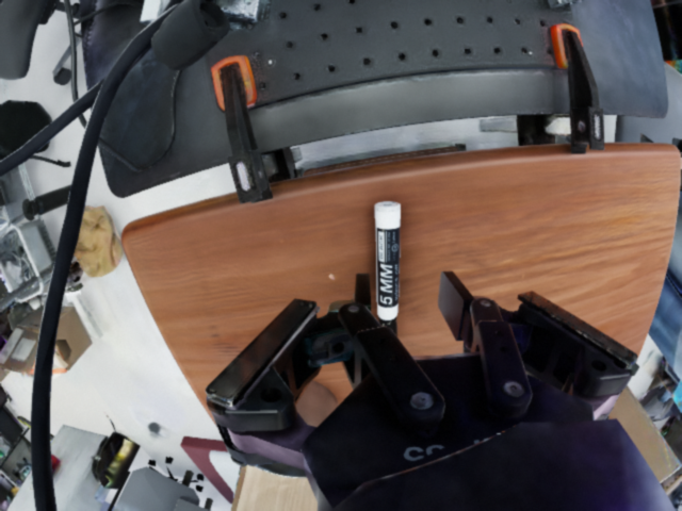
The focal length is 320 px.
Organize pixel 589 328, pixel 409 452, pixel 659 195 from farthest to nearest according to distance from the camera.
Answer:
pixel 659 195 > pixel 589 328 > pixel 409 452

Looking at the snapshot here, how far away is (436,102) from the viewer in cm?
21.2

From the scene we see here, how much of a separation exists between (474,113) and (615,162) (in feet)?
0.484

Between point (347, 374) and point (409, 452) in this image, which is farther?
point (347, 374)

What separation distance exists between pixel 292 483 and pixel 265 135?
409 mm

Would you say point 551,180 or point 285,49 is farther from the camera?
point 551,180

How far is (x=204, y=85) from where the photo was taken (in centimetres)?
20.9

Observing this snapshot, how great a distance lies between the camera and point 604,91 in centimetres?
19.2

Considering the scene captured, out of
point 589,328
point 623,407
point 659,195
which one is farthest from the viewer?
point 623,407

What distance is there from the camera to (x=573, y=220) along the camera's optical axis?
0.224 m

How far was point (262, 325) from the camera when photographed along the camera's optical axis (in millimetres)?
270

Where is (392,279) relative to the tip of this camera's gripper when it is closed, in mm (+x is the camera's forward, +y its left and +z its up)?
(60, -4, 0)

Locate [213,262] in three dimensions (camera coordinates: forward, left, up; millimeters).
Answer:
(247, 106, -6)

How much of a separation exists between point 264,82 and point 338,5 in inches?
3.10

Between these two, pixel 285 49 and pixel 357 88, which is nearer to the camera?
pixel 285 49

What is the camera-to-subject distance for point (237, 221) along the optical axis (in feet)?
0.765

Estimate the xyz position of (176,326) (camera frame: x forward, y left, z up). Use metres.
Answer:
(0.275, 0.162, -0.070)

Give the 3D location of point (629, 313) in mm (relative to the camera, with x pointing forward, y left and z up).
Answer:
(263, -347, -70)

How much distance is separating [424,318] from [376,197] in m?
0.115

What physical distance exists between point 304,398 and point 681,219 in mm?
584

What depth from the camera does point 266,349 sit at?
0.092m

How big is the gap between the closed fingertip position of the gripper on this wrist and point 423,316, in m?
0.105

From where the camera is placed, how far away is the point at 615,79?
0.186 metres

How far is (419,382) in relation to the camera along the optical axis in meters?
0.076

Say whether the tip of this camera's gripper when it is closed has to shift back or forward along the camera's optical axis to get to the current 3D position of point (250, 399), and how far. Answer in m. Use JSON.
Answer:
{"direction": "back", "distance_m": 0.096}

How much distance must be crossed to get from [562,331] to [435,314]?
16.7 centimetres

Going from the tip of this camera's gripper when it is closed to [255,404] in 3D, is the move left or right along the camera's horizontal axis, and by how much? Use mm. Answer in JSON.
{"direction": "left", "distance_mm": 57}
